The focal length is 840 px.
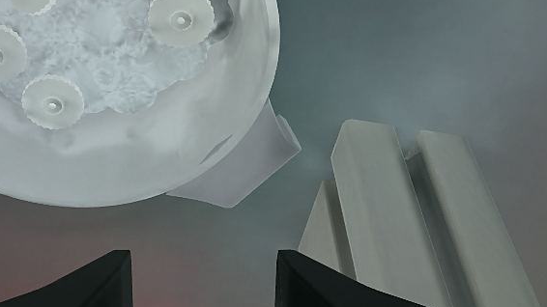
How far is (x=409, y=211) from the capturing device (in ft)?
0.762

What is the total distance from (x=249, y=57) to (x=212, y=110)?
1.9cm

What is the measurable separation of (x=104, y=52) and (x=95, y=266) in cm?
11.0

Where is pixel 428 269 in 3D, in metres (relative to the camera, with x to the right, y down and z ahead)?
(0.038, 0.029, 0.215)

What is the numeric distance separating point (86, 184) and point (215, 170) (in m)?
0.034

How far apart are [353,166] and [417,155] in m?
0.034

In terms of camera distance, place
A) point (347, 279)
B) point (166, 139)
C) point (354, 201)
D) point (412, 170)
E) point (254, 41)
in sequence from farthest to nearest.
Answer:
point (412, 170) → point (354, 201) → point (166, 139) → point (254, 41) → point (347, 279)

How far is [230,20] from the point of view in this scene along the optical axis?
0.210 meters

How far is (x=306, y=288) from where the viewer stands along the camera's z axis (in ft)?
0.331

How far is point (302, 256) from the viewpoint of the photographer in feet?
0.402

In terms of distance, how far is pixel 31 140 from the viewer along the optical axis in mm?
216

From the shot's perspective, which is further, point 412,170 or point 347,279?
point 412,170

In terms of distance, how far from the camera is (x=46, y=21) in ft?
0.669

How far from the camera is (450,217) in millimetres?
237

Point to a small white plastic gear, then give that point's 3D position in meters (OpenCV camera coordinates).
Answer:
(177,13), at (-0.023, -0.033, 0.199)

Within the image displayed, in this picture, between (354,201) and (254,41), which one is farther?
(354,201)

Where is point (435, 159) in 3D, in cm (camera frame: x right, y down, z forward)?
(4.8, 0.2, 25.6)

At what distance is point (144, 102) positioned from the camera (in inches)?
8.76
